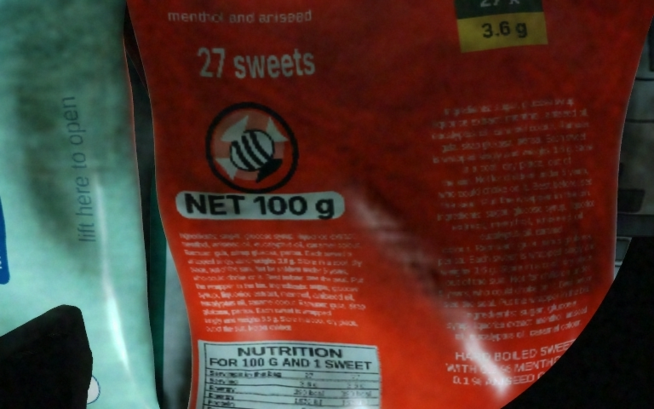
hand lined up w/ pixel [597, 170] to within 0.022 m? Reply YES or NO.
NO
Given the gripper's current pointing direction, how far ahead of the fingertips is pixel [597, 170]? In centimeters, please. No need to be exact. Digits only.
4
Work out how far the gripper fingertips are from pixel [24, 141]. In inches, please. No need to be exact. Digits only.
4
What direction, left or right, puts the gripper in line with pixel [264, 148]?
left
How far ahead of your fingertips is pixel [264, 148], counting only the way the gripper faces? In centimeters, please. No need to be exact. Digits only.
4
